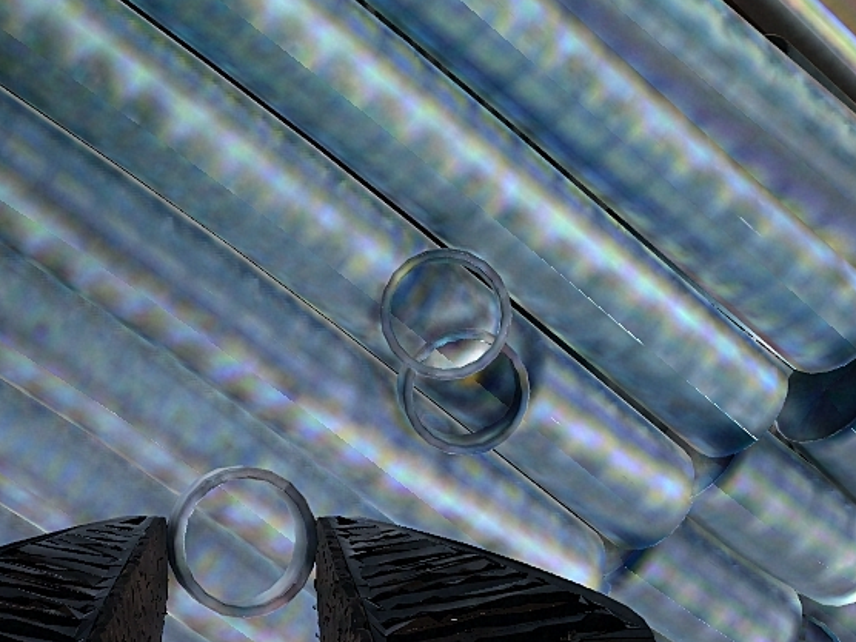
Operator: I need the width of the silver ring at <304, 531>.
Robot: 0.018 metres.
